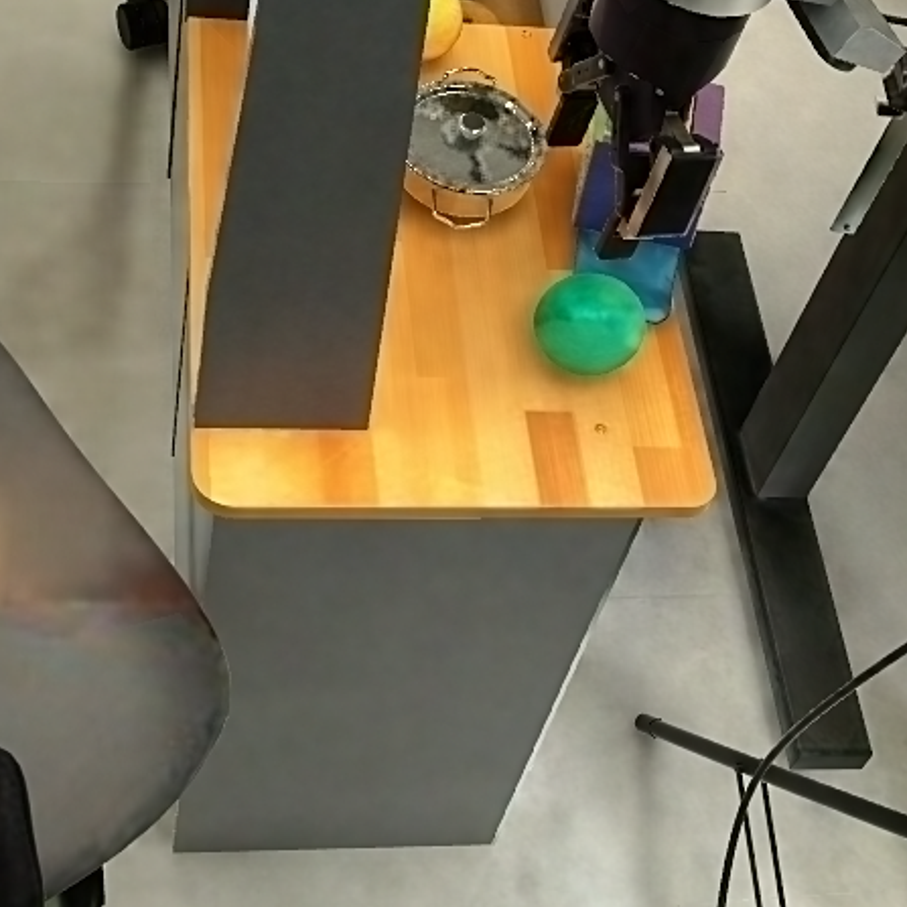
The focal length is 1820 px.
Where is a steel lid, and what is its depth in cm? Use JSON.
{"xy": [496, 159], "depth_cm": 112.9}
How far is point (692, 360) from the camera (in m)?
1.862
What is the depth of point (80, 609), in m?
1.035
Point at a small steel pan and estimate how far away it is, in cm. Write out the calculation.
Location: (485, 203)
Edge pixels: (409, 194), (512, 204)
Apparent size = √((512 - 409)² + (204 - 194)²) = 103 px
Real size ≈ 6.5 cm
Distance = focal length · real size / apparent size = 1820 · 6.5 / 103 = 114.9 cm
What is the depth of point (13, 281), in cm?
178.1
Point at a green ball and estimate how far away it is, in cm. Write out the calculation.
Location: (599, 319)
Edge pixels: (534, 323), (644, 323)
Apparent size = 644 - 534 = 110 px
Real size ≈ 6.3 cm
Distance = focal length · real size / apparent size = 1820 · 6.3 / 110 = 104.2 cm
